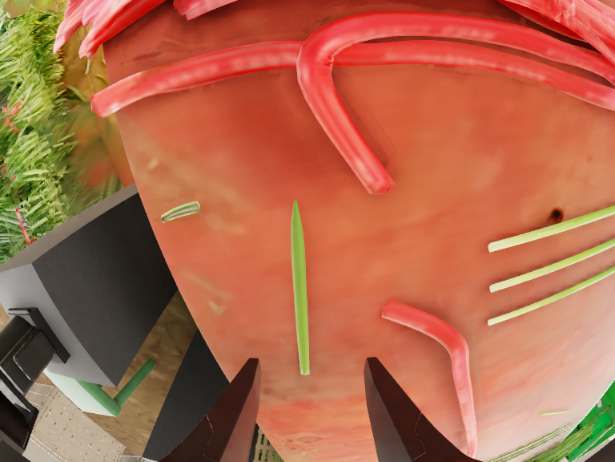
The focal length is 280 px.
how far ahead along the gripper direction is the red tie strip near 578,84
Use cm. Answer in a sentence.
To be level with the red tie strip near 578,84, the gripper must still advance 2.5 cm.
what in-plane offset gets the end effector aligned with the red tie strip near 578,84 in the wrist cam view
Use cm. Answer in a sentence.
For the TCP to aim directly at the red tie strip near 578,84, the required in-plane correction is 12.8 cm right and 12.7 cm up.
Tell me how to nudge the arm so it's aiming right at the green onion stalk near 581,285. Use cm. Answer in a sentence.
For the TCP to aim directly at the green onion stalk near 581,285, the required in-plane correction is 18.7 cm right and 0.8 cm up.
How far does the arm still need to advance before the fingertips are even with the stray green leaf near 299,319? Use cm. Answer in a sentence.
To be level with the stray green leaf near 299,319, the gripper must still advance 3.3 cm.
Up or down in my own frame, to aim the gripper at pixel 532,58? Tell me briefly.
The gripper should go up.
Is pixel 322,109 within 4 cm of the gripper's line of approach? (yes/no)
No.
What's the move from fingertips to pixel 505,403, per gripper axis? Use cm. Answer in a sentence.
The end effector reaches pixel 505,403 with its fingertips after moving 19.1 cm right, 13.7 cm down and 2.8 cm forward.
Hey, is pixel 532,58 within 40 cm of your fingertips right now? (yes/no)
Yes.
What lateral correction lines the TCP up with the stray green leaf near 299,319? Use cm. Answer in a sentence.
The left-right offset of the stray green leaf near 299,319 with respect to the end effector is 0.6 cm left.
